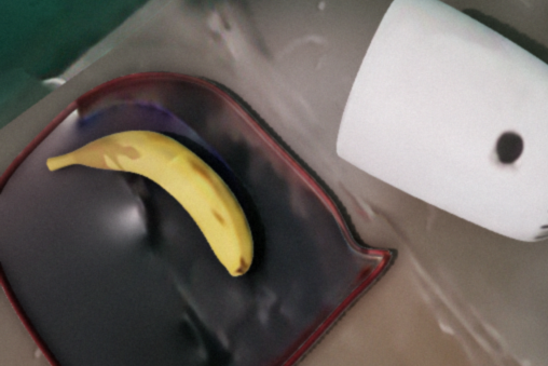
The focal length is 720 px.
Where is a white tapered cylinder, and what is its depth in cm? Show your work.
Position in the image: (454, 100)
Edge pixels: (437, 207), (518, 45)
Span in the image = sqrt((518 - 437)^2 + (207 - 45)^2) = 181 px
Actual span ≈ 10.0 cm
Distance from the camera = focal length * actual span / span in the image = 720 * 10.0 / 181 = 39.8 cm
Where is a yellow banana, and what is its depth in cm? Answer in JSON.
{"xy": [201, 199], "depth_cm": 46.4}
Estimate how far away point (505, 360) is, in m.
0.452
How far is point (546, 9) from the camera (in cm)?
49.6
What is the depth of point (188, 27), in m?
0.532
